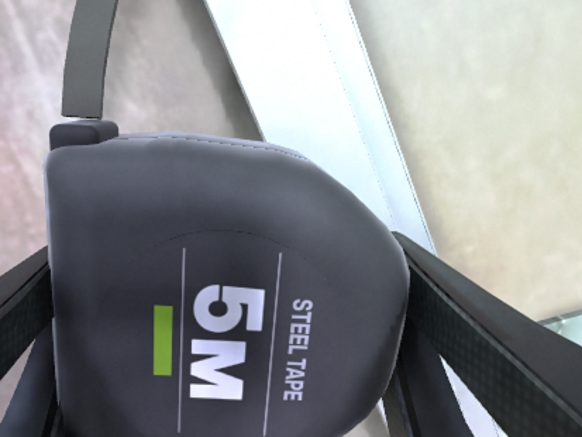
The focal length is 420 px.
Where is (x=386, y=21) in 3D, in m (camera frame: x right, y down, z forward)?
(0.034, -0.072, 0.159)

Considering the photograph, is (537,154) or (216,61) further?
(537,154)

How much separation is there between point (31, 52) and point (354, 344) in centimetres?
15.0

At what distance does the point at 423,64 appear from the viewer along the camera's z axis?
166mm

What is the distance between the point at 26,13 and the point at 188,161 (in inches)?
4.96

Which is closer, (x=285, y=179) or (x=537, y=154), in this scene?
(x=285, y=179)

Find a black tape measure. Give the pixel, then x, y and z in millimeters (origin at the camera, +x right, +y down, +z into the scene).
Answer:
(190,264), at (-16, 7, 65)

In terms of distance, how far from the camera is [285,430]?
0.08m

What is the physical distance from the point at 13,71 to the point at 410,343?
15.8cm

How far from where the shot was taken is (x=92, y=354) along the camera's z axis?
0.220 feet

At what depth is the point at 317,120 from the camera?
0.482ft

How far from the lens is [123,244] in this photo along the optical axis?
63mm

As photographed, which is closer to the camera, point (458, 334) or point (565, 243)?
point (458, 334)

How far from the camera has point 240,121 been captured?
16.1 centimetres

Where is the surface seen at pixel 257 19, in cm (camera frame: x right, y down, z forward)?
(-1.1, -6.4, 13.5)

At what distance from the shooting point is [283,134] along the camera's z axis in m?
0.15

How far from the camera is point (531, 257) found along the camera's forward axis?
195 millimetres

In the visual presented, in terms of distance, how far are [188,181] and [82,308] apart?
2.7 centimetres
